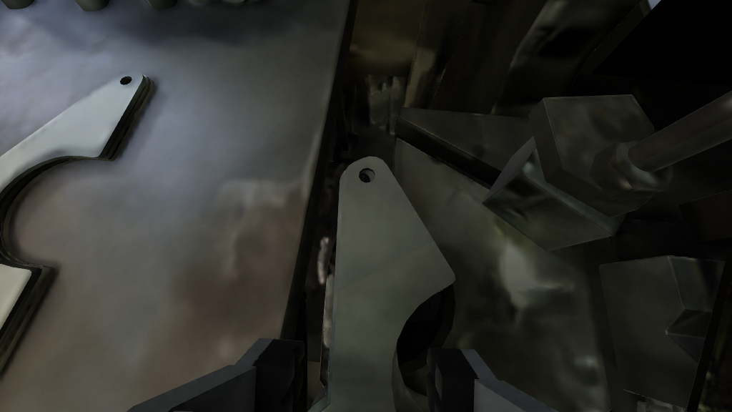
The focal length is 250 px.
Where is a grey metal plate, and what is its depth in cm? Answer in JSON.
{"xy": [394, 252], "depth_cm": 10.2}
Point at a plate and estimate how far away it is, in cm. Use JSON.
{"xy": [93, 121], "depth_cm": 15.4}
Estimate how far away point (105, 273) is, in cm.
13.2
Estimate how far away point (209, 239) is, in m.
0.14
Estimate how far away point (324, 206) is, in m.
1.00
